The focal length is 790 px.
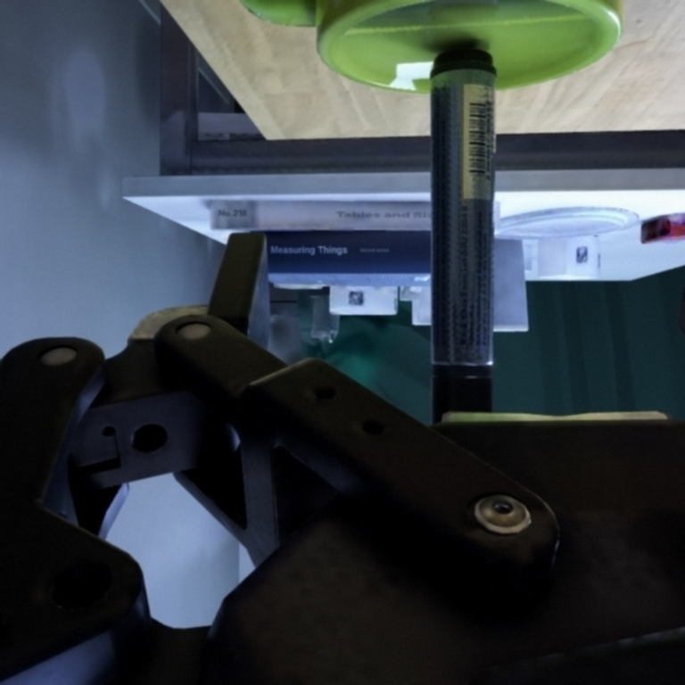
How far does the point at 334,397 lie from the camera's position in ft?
0.309

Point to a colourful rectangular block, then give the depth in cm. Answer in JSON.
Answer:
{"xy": [665, 226], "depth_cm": 90.1}

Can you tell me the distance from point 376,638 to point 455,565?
1.0 centimetres

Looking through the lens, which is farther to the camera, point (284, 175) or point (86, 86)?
point (86, 86)

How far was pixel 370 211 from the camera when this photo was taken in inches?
32.19

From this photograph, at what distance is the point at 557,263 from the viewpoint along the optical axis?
3.508 feet

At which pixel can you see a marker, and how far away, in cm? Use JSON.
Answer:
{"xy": [458, 125], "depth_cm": 21.8}

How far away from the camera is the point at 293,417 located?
91 millimetres

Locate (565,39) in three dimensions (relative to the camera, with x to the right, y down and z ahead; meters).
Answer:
(0.062, -0.084, 0.221)

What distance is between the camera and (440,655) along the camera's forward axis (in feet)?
0.232

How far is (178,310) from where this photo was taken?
0.133 meters

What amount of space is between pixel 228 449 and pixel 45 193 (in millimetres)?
1447

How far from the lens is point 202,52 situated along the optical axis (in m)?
0.493

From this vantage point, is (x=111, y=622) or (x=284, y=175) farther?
(x=284, y=175)

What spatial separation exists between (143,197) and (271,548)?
2.461 feet

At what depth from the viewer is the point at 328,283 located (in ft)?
3.197

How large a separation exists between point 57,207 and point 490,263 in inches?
55.48

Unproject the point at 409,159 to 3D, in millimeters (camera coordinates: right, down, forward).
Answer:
(69, -187, 807)

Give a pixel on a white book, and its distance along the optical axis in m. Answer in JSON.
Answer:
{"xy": [359, 215], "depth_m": 0.818}

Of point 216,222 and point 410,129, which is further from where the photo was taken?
point 216,222
